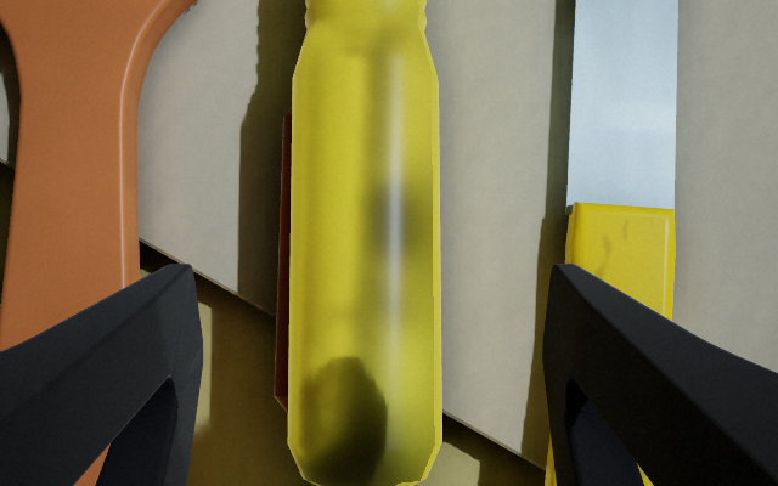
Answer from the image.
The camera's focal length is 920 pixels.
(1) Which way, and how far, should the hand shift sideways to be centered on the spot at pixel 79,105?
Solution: About 0.057 m left, I think.
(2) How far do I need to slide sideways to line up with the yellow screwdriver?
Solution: Looks like 0.006 m left.
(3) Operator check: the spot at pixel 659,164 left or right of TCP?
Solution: Hmm, right.
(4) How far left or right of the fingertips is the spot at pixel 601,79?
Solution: Best guess: 0.043 m right.
